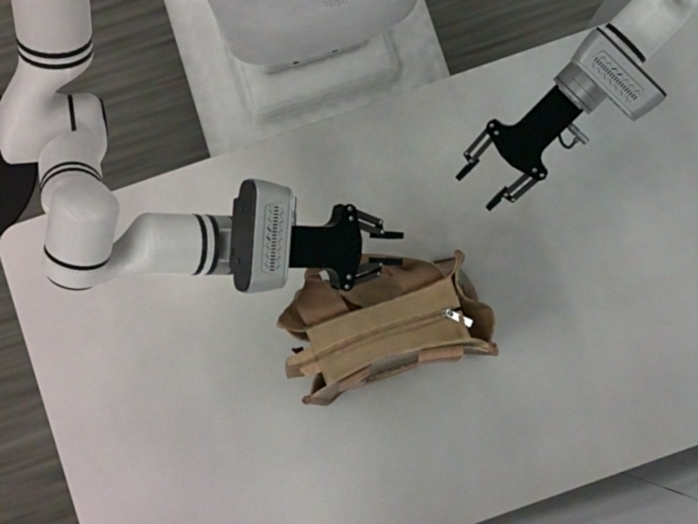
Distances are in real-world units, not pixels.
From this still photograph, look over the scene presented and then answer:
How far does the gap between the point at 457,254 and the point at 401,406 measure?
0.941ft

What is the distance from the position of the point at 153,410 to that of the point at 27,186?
0.980 metres

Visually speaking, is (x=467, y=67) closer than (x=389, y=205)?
No

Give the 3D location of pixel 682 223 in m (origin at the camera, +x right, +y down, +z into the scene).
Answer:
(0.468, -0.054, 1.246)

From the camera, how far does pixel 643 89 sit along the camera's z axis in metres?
0.871

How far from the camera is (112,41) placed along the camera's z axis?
2.063 m

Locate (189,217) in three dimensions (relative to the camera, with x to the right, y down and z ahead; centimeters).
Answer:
(-14.7, -4.1, 81.9)

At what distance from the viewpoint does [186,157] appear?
79.81 inches

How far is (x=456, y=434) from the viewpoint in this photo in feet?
3.989

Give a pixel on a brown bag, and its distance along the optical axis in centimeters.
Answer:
(440,326), 104.0 centimeters

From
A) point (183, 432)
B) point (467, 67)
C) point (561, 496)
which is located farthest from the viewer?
point (467, 67)

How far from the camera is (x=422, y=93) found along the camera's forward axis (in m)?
1.275

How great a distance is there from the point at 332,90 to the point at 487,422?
75.3 centimetres

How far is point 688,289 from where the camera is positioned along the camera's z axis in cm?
123.5

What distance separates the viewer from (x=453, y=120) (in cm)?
126.9

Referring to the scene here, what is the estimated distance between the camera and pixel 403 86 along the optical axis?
1719 millimetres

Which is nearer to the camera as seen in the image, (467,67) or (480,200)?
(480,200)

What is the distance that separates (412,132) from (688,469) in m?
0.620
